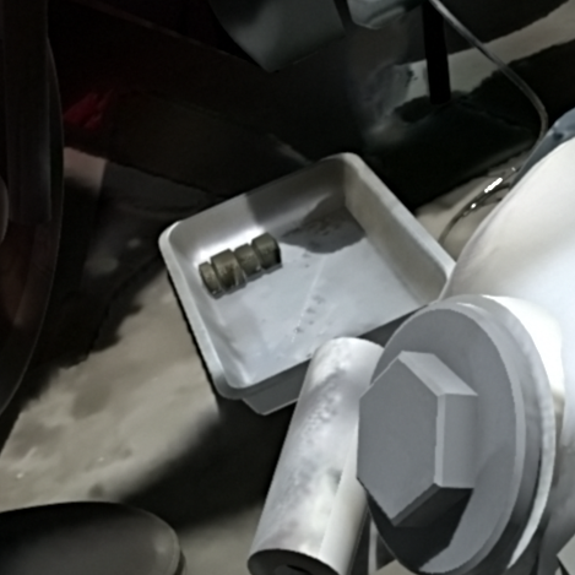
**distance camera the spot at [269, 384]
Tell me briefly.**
0.835 m.

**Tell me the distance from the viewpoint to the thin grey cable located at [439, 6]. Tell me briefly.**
Depth: 0.905 m.

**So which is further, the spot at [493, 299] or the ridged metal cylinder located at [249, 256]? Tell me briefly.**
The more distant is the ridged metal cylinder located at [249, 256].

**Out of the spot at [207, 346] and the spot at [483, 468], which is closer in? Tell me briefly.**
The spot at [483, 468] is closer.

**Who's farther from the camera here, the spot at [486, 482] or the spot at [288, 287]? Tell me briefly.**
The spot at [288, 287], I'd say.

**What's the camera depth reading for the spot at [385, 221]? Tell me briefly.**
Around 1.016 m.

